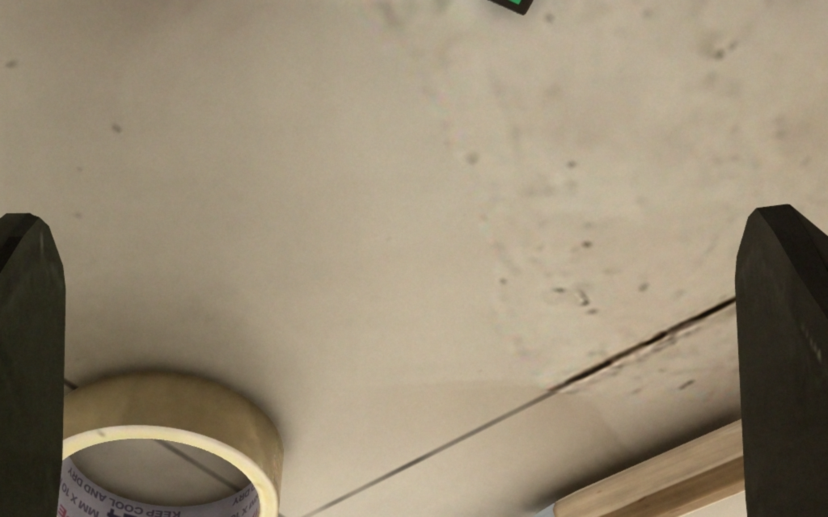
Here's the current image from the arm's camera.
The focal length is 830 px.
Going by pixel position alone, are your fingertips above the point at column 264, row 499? Yes
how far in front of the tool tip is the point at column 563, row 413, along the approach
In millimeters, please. 138 millimeters
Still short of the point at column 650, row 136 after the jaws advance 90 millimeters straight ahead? Yes
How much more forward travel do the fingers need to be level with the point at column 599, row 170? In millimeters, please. 134 millimeters
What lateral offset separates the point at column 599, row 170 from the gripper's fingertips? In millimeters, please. Right 58 millimeters
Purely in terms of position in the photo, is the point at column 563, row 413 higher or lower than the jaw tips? Lower
